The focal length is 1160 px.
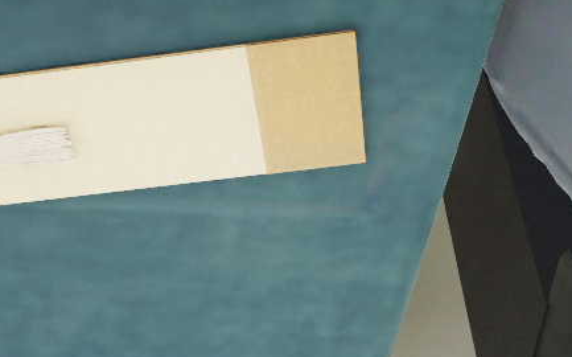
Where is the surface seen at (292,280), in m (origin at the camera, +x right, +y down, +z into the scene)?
(0.003, 0.048, 0.545)

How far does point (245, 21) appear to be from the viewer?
43.6 cm

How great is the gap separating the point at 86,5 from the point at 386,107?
0.127 m

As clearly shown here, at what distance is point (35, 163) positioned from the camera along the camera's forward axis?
472mm

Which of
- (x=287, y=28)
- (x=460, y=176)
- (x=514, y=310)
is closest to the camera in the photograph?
(x=287, y=28)

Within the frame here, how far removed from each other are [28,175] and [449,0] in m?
0.186

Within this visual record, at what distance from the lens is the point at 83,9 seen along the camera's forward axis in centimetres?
42.7

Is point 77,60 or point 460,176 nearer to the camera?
point 77,60

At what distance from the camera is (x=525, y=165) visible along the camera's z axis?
80.2cm

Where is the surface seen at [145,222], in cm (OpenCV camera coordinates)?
(-6.2, 2.0, 51.1)

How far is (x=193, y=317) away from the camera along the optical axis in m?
0.560

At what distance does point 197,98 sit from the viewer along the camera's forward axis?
0.457m

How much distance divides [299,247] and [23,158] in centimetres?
13.4

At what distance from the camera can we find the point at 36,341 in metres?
0.567

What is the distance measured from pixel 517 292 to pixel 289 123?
35.1 centimetres

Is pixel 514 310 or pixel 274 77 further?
pixel 514 310

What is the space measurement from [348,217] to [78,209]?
0.118 metres

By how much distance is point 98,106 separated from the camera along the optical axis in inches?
18.00

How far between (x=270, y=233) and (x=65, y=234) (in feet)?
0.300

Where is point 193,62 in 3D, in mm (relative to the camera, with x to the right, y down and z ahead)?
(-35, -44, 445)

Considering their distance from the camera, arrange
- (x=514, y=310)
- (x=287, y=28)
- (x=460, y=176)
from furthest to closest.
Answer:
(x=460, y=176) → (x=514, y=310) → (x=287, y=28)

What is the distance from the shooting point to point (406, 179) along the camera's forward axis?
0.501m

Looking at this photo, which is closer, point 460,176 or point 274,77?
point 274,77
